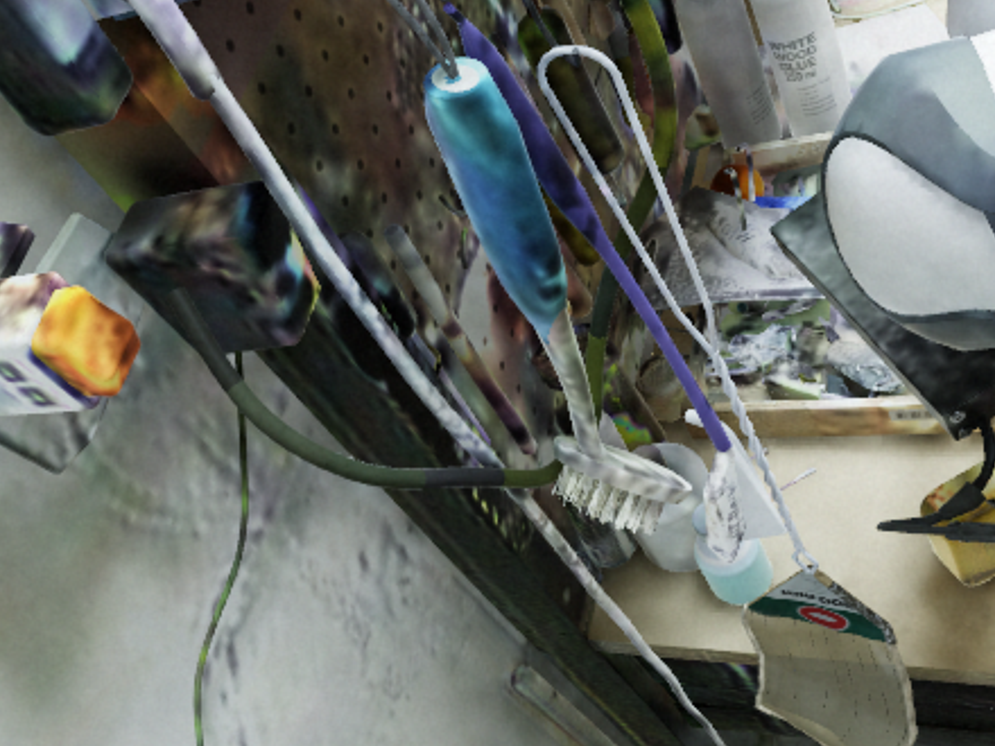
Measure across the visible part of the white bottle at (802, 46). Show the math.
Physical size ≈ 5.1 cm
Opposite edges: (769, 57), (837, 36)
Size in the image = √((837 − 769)² + (57 − 36)²) = 71 px
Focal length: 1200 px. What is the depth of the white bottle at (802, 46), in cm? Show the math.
Distance = focal length × physical size ÷ size in the image = 1200 × 5.1 ÷ 71 = 86.2 cm
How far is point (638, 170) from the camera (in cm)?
95.1
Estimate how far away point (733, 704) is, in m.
0.908
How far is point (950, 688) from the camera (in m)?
0.775
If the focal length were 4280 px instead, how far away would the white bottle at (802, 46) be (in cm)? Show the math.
Distance = focal length × physical size ÷ size in the image = 4280 × 5.1 ÷ 71 = 307.4 cm
